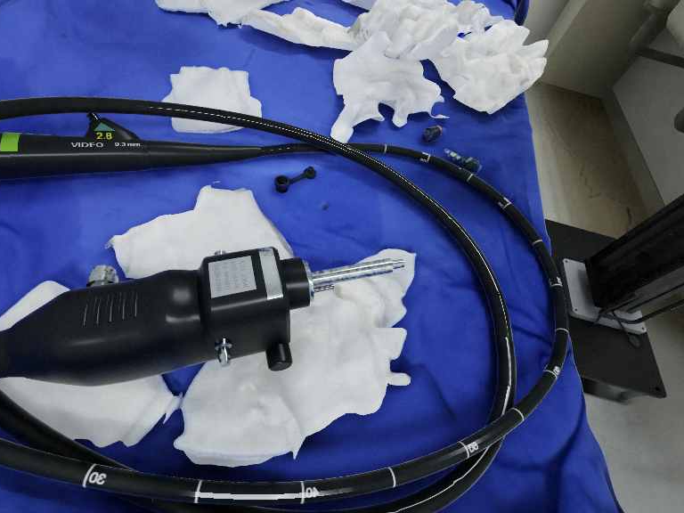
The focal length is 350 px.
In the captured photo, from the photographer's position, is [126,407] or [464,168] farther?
[464,168]

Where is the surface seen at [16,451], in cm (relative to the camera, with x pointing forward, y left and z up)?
(15.4, 15.1, -9.0)

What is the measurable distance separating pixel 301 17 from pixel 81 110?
14.01 inches

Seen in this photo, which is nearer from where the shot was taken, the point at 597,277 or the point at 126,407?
the point at 126,407

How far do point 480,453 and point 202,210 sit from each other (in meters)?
0.27

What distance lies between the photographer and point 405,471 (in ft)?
0.63

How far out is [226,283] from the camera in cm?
18.1

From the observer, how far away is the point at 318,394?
0.22 meters

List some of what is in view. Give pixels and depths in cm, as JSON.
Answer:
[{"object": "crumpled gauze", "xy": [409, 90], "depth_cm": 42.4}]

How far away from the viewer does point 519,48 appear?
1.705 feet

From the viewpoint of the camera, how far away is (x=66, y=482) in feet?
0.51

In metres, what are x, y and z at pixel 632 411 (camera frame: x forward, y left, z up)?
(1.193, -0.963, -0.514)

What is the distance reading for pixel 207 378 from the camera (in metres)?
0.22

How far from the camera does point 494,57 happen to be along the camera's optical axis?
49.3 centimetres

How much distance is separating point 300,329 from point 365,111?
26.9 centimetres

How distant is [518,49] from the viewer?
1.708 feet

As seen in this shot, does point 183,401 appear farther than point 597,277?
No

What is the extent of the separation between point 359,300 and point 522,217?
0.21 m
